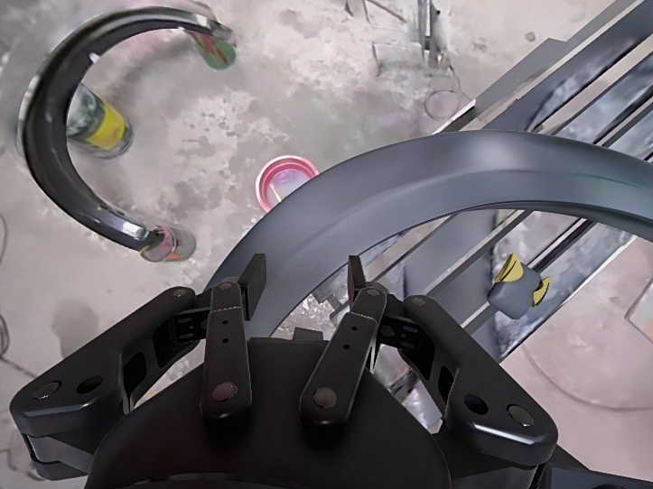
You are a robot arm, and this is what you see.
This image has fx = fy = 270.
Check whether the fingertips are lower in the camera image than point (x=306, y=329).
No.
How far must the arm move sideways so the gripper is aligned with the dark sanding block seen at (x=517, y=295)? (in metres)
Right 0.275 m.
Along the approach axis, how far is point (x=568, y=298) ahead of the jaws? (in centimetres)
Around 19.6 cm.
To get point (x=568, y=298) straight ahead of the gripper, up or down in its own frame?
Down.
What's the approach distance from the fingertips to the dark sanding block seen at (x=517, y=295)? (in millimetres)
Around 179 mm.
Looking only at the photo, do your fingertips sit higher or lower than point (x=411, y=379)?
Higher.
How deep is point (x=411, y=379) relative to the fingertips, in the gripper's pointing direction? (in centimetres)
Around 14.7 cm.
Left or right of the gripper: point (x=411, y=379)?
Right.
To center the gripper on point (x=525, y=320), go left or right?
Right.
